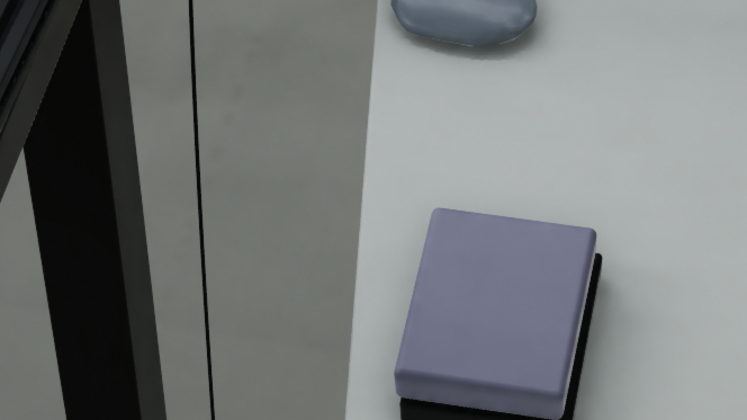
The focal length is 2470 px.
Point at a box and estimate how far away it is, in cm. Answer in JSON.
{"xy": [529, 276], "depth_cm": 94.2}
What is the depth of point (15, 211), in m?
2.029
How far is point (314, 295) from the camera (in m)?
1.955
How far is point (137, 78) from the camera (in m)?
2.135
